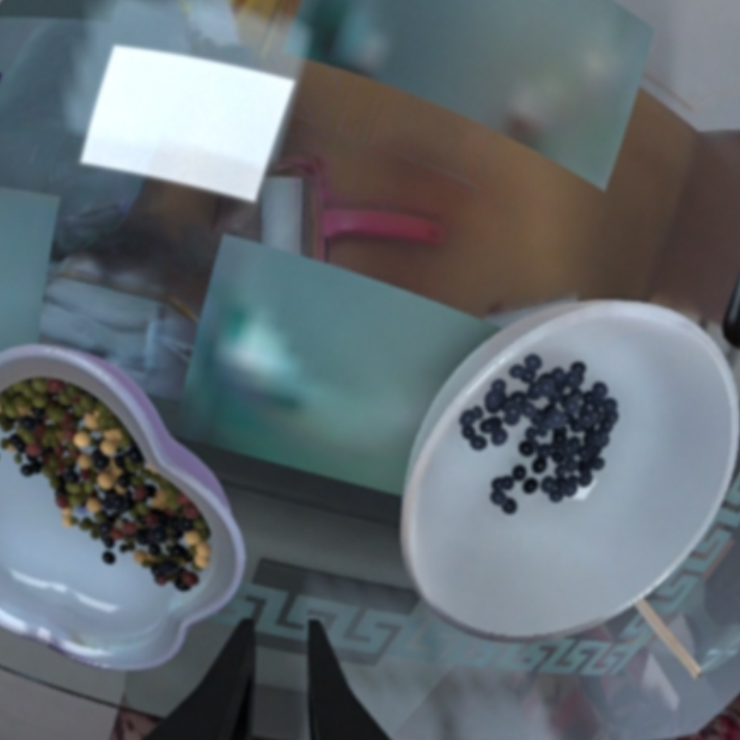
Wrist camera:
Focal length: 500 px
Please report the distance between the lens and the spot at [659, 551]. 6.2 in
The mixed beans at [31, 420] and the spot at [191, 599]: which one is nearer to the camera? The mixed beans at [31, 420]
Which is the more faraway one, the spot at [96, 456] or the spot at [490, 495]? The spot at [490, 495]
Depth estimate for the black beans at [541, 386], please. 6.3 in
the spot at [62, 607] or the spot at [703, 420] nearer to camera The spot at [703, 420]
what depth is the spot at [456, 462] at 6.9 in
